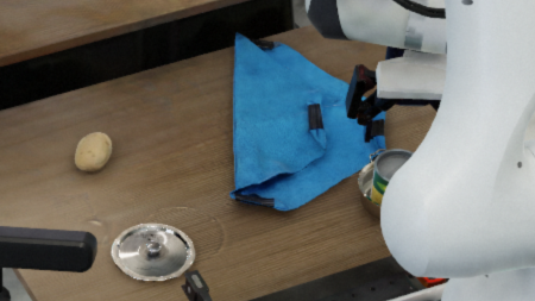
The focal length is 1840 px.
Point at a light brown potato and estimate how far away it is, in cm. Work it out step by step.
Location: (89, 146)
Opposite edges: (76, 151), (111, 151)
Apparent size = 111 - 76 = 35 px
True size ≈ 4.3 cm
Depth = focal length * true size / apparent size = 1840 * 4.3 / 35 = 226.1 cm
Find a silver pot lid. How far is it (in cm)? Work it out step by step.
Location: (148, 258)
Opposite edges: (111, 252), (194, 252)
Apparent size = 194 - 111 = 83 px
True size ≈ 9.7 cm
Depth = focal length * true size / apparent size = 1840 * 9.7 / 83 = 215.0 cm
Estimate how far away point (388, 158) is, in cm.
226.4
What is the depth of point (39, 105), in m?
2.344
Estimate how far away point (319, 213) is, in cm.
225.4
